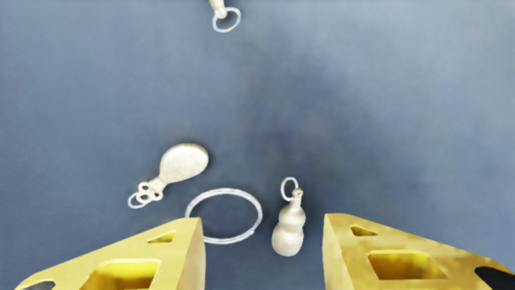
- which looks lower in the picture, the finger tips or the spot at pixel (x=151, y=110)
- The finger tips.
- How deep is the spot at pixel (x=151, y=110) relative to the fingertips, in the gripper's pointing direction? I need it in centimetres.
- 4.3 centimetres.
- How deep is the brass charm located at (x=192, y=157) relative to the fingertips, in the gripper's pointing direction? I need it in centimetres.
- 4.0 centimetres.
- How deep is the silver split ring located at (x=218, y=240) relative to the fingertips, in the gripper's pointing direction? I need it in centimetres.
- 4.3 centimetres.
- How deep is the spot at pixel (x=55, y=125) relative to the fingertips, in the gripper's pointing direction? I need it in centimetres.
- 4.1 centimetres.
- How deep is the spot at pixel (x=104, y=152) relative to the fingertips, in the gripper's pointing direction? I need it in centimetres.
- 4.2 centimetres.
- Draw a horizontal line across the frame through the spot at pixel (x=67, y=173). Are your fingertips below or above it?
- Below.
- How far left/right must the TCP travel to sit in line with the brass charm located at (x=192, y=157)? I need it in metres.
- Left 0.022 metres.
